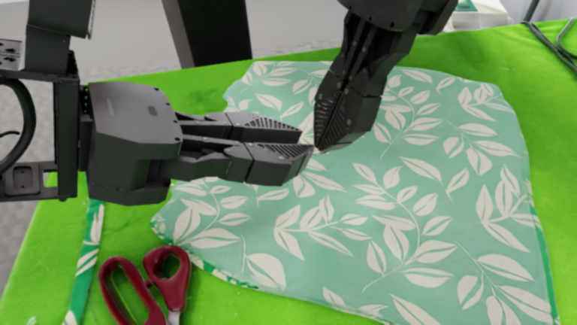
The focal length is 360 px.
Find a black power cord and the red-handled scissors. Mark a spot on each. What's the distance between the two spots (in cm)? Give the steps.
Black power cord: pixel (556, 51), depth ≈ 57.3 cm
Red-handled scissors: pixel (173, 289), depth ≈ 32.1 cm
Offset across the image ≈ 60.9 cm
Depth offset = 57.3 - 32.1 = 25.2 cm
Distance = √(offset across the image² + depth offset²) = √(60.9² + 25.2²) = 65.9 cm
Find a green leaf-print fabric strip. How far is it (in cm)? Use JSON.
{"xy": [77, 297], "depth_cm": 32.9}
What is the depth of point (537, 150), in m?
0.435
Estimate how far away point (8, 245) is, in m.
1.241
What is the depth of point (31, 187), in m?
0.250
